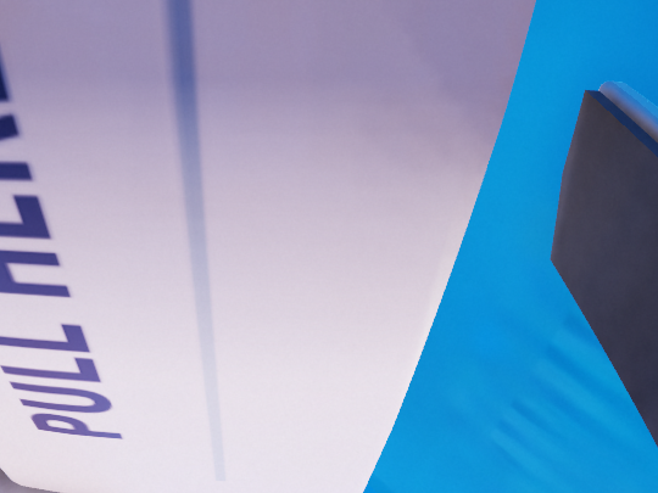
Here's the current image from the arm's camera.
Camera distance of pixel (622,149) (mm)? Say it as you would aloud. eighty millimetres
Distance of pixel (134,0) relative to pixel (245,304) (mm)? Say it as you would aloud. thirty-one millimetres
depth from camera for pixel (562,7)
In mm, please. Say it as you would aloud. one hundred fifteen millimetres
